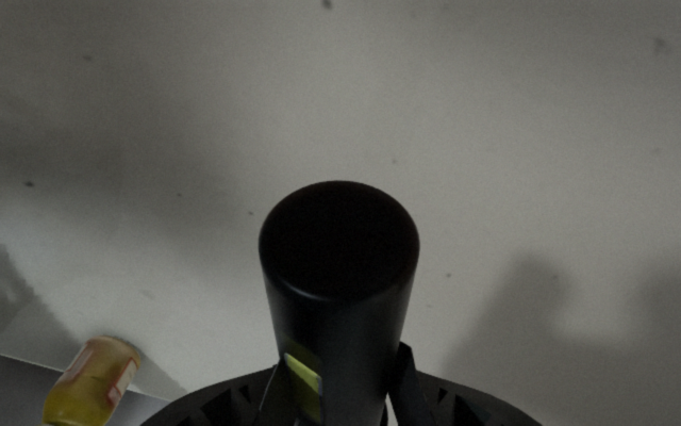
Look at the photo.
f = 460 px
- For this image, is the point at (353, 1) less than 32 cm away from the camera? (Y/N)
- Y.
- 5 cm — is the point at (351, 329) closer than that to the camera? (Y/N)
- N.
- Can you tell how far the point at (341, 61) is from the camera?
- 17 cm.
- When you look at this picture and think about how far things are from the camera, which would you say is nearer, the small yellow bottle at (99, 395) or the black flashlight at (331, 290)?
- The black flashlight.
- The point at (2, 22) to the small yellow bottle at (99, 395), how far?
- 22 cm.
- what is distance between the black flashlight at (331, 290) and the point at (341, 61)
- 13 cm.
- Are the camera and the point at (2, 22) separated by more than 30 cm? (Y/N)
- N.
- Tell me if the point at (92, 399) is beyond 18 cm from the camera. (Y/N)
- Y.
